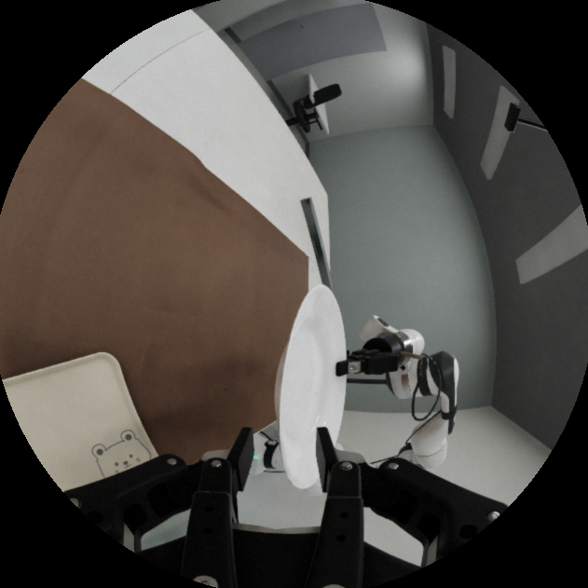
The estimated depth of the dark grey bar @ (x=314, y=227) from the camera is 116.5 centimetres.
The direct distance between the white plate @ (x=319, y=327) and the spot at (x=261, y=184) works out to 68.6 centimetres.
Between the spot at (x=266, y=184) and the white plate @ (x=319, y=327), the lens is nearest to the white plate @ (x=319, y=327).
